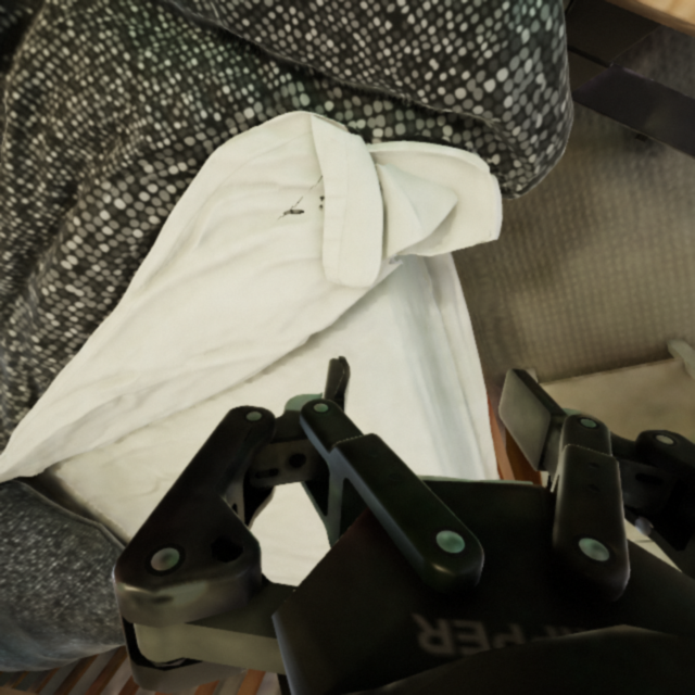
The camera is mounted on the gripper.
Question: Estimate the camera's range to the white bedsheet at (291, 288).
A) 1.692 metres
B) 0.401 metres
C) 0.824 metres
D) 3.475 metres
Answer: B)

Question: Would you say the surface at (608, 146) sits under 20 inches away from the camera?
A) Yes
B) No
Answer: B)

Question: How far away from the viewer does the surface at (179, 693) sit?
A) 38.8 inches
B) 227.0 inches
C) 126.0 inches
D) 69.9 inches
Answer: A)

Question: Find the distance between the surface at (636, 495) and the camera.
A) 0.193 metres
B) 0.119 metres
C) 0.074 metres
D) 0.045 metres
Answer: B)

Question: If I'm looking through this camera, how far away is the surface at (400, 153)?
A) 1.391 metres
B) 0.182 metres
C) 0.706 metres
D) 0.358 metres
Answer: D)

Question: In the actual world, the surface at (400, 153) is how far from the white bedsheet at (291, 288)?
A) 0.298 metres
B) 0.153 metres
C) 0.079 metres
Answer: B)

